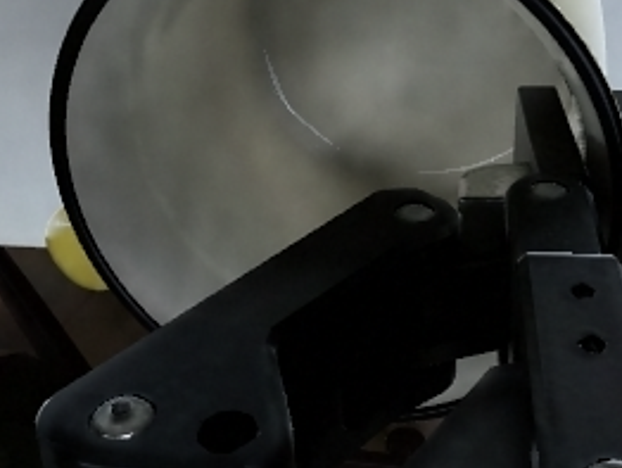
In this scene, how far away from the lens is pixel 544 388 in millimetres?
86

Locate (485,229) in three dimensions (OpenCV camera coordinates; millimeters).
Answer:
(24, -1, 129)

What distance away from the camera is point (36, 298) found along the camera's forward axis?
1.23m

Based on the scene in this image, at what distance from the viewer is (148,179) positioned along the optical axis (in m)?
0.18

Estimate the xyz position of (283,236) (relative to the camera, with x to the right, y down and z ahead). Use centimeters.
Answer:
(-0.6, 0.0, 20.9)

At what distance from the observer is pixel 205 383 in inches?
3.77

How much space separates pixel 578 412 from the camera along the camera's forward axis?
0.08 metres

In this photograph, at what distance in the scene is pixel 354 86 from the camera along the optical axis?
8.94 inches

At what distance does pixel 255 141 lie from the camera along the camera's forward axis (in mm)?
221

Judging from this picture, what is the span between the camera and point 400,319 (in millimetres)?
124

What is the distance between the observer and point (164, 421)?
9.1cm
